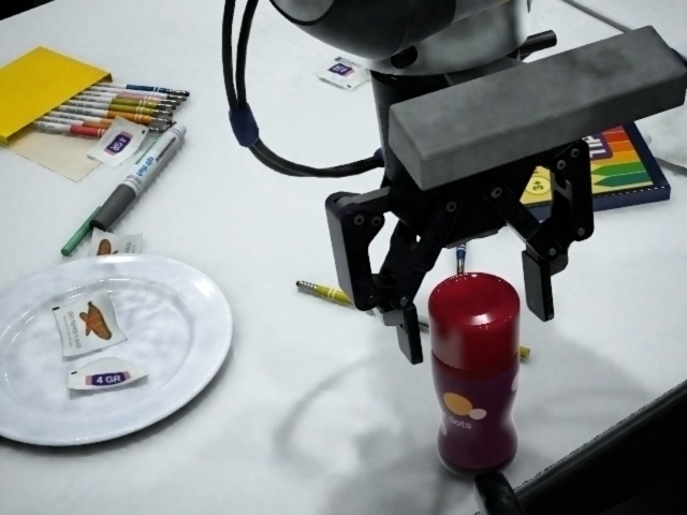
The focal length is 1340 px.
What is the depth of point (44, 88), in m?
1.16
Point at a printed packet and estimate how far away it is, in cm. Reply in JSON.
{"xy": [130, 136], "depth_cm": 109.6}
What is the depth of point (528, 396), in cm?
83.9
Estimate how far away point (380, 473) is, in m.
0.80
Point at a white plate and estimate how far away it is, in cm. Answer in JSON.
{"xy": [181, 329], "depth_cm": 91.1}
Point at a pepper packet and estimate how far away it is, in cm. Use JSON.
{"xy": [76, 328], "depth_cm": 92.0}
